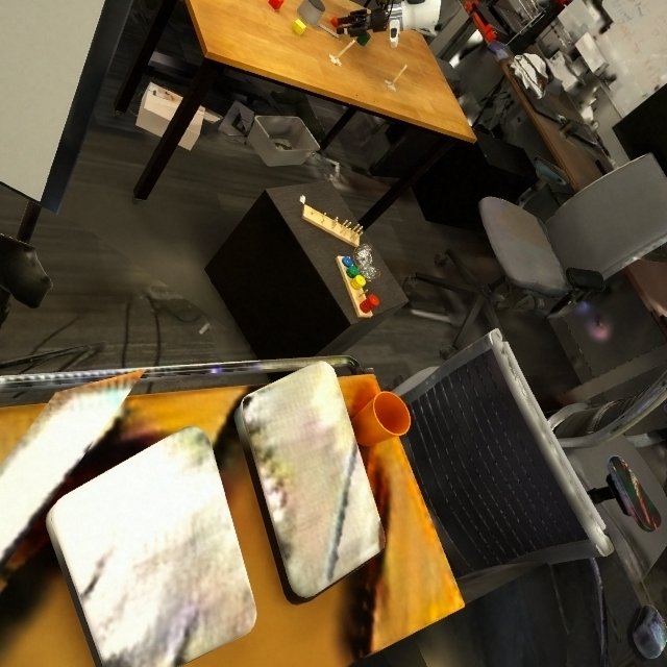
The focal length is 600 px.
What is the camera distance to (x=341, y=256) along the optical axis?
188.9 cm

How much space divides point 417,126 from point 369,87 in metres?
0.271

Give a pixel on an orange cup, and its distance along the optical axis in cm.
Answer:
[373, 423], 96.2 cm

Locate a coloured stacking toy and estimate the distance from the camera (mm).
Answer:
(356, 297), 1835 mm

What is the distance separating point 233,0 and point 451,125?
0.926 meters

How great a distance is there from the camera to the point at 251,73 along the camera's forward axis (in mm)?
1774

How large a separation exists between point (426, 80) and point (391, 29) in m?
0.412

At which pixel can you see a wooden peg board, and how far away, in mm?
[325, 222], 1929 mm

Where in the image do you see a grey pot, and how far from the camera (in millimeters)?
(306,8), 1995 millimeters

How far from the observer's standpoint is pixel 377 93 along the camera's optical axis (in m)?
2.075

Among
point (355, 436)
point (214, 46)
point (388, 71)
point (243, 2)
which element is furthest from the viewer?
point (388, 71)

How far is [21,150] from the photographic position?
501 mm

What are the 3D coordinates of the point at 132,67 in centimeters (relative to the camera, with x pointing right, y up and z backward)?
(-70.7, 93.8, -211.3)

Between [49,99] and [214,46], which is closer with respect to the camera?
[49,99]

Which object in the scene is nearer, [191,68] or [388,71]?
[388,71]

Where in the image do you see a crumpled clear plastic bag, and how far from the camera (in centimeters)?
[364, 261], 191.8 centimeters

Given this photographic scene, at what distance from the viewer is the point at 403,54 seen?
2.376 m

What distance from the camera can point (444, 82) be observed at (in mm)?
2480

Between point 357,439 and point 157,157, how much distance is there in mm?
1349

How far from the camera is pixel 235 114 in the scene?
2735 millimetres

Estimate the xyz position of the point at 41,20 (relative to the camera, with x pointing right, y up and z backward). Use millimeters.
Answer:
(-212, 227, -435)

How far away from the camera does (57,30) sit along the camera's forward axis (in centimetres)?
43.9
